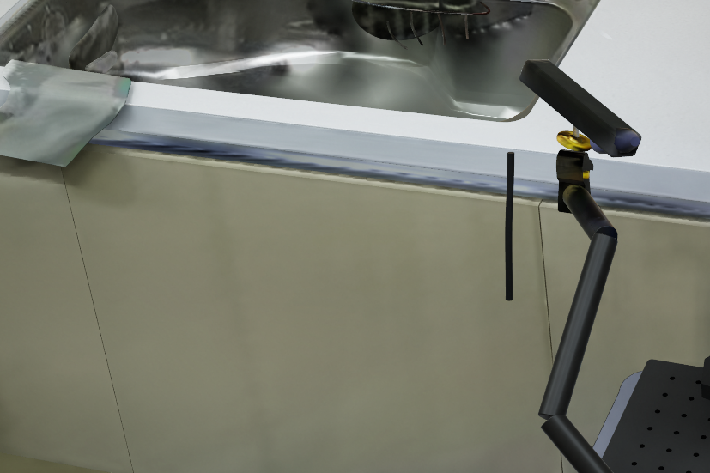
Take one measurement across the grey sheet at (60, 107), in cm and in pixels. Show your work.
Physical size ≈ 13.4 cm
Edges: (50, 163), (67, 68)
Size in the image = √((67 − 50)² + (163 − 68)²) = 97 px
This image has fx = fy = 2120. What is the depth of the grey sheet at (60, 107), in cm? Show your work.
Depth = focal length × physical size / size in the image = 2120 × 13.4 / 97 = 292.9 cm
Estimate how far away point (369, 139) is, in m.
2.73
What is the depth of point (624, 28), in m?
2.88
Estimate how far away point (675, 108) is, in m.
2.69
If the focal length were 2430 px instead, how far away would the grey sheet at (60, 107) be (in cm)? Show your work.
Depth = focal length × physical size / size in the image = 2430 × 13.4 / 97 = 335.7 cm
